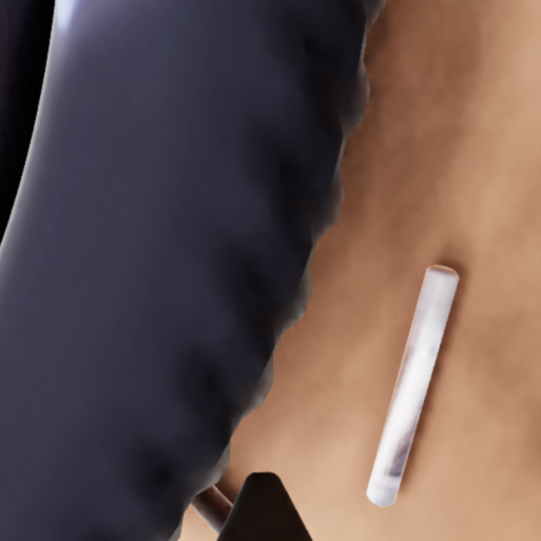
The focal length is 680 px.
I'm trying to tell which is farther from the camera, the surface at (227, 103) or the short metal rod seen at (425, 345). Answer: the short metal rod seen at (425, 345)
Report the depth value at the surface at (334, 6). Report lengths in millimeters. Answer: 93 millimetres
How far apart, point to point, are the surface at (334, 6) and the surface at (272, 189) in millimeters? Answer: 27 millimetres
